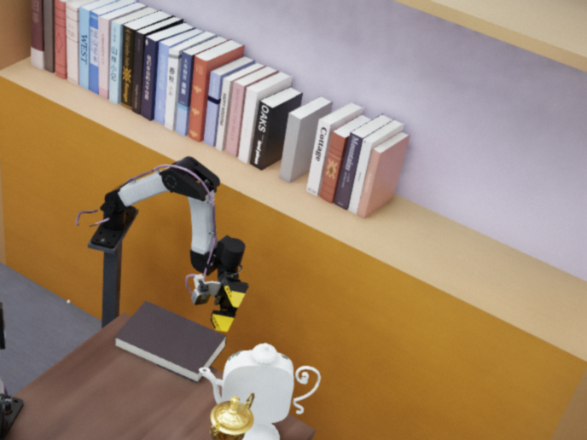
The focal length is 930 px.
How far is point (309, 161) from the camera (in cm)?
269.0
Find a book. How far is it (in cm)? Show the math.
Pixel: (143, 339)
Edge pixels: (126, 322), (214, 360)
Apparent size = √((214 - 126)² + (360 - 322)²) = 96 px
Actual size ≈ 24.3 cm
Depth = focal length · actual size / apparent size = 930 · 24.3 / 96 = 235.4 cm
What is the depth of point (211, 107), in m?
2.69
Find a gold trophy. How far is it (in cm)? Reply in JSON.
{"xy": [234, 415], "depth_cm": 186.6}
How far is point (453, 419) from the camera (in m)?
2.58
